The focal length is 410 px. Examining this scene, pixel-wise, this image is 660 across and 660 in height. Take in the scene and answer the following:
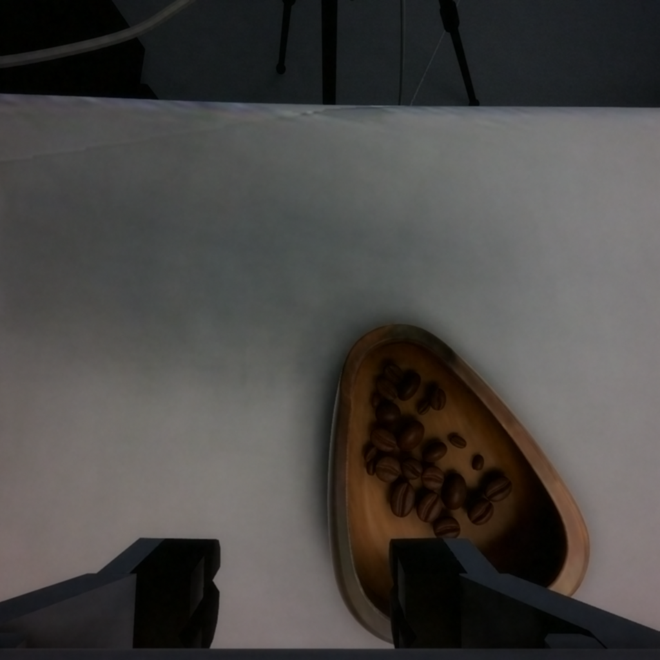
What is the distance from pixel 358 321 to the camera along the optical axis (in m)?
0.155

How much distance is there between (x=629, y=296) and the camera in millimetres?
147

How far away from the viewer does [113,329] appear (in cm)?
16.5

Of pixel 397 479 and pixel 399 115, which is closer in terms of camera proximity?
pixel 397 479

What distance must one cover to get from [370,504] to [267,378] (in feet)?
0.193

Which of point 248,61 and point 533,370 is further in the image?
point 248,61

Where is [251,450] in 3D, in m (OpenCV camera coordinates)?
(-0.030, 0.045, 0.154)

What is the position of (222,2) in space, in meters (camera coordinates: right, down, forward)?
(-0.276, -0.836, 1.044)

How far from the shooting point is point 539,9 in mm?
957

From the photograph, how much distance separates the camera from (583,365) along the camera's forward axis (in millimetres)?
146

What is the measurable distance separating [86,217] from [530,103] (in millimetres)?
1055

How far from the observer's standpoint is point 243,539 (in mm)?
150

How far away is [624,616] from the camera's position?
135 mm

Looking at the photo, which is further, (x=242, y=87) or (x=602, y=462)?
(x=242, y=87)

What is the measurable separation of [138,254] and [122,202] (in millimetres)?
25

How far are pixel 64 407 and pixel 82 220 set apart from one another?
7.7cm

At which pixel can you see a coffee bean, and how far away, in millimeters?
(497, 483), 134 millimeters

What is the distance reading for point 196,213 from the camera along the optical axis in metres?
0.167
